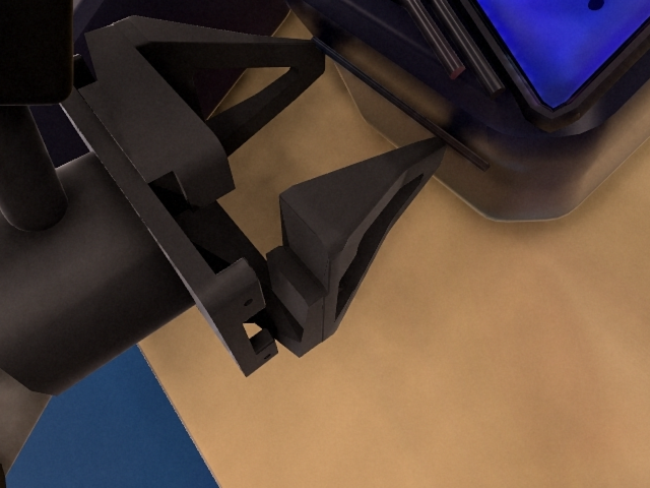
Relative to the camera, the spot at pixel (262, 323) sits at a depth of 147 mm.
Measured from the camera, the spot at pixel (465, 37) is 111 mm away.
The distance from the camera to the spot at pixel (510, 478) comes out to 177 mm.
